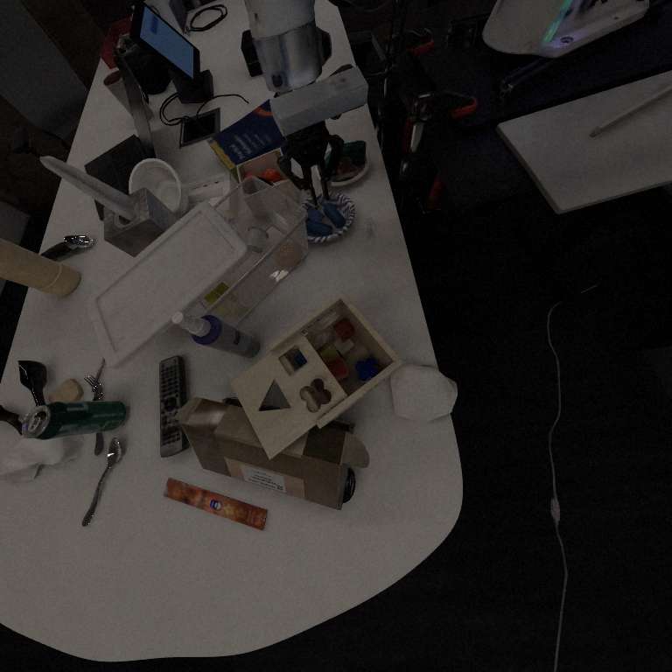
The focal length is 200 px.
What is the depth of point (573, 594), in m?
0.79
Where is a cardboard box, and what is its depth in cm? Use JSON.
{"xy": [306, 463], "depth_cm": 27.7}
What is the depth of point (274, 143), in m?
0.60
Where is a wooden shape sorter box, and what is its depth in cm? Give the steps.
Pixel: (318, 377)
Edge pixels: (249, 420), (373, 328)
Span in pixels = sqrt((373 - 249)^2 + (420 - 328)^2) = 154 px
Actual span ≈ 21.7 cm
Distance from the camera = focal length * actual span / span in pixels = 200 * 21.7 / 154 = 28.2 cm
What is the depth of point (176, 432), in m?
0.41
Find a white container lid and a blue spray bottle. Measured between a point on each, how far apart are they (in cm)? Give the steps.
White container lid: at (149, 286), depth ≈ 40.5 cm
Blue spray bottle: at (217, 339), depth ≈ 33.6 cm
Difference across the image ≈ 20.3 cm
Depth difference = 40.5 - 33.6 = 6.9 cm
Straight-line distance = sqrt(difference across the image^2 + depth difference^2) = sqrt(20.3^2 + 6.9^2) = 21.4 cm
